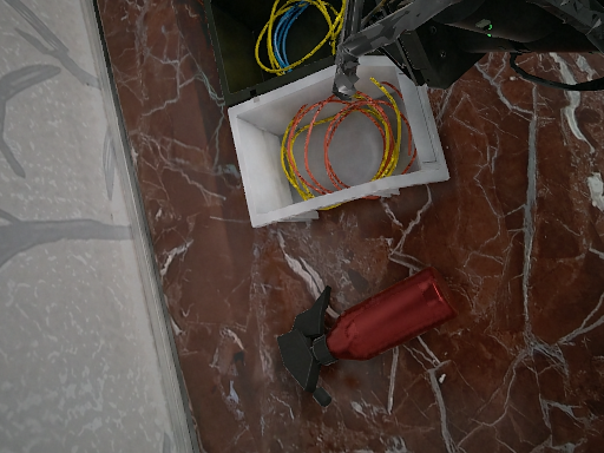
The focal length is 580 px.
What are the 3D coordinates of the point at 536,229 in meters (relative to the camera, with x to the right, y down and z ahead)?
(0.208, 0.003, 0.514)

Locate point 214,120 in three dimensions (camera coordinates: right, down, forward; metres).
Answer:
(-0.100, -0.120, 0.659)

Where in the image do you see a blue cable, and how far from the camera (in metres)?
[283, 47], 0.620 metres

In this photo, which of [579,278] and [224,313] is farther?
[224,313]

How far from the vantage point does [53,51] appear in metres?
0.71

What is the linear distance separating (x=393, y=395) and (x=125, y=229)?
38.1 cm

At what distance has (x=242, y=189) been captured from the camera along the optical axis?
63.9 cm

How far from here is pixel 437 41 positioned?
0.39 m

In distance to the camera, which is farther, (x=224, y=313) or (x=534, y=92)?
(x=224, y=313)

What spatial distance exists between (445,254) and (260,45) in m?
0.30

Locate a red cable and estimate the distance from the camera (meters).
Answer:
[323, 102], 0.545 meters

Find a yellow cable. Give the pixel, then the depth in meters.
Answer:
(323, 2), 0.597 meters

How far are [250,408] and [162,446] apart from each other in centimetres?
12.4

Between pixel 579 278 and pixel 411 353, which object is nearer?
pixel 579 278

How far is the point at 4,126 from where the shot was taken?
0.61 m

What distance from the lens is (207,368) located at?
2.113 feet

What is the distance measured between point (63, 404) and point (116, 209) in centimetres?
24.6

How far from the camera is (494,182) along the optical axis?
531 millimetres

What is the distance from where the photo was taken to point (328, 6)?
0.60 meters

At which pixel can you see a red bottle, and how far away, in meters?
(393,307), 0.511 meters

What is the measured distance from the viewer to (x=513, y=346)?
51.6cm
